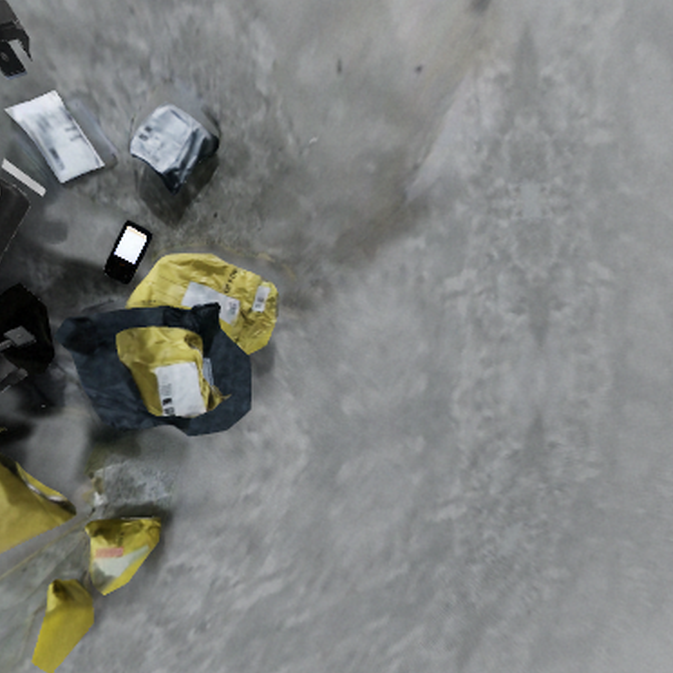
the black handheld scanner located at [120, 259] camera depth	0.66 meters
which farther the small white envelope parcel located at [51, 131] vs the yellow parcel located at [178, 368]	the small white envelope parcel
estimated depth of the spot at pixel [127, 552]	0.54 meters
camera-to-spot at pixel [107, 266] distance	0.64 meters
